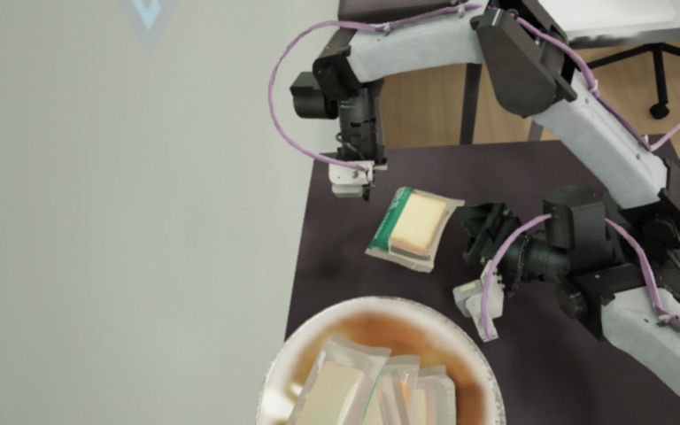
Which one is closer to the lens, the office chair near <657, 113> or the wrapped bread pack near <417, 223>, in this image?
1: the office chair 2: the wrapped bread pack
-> 2
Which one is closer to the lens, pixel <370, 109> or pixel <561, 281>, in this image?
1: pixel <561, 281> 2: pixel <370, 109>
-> 1
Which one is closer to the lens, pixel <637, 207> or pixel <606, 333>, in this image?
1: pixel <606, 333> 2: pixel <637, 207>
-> 1
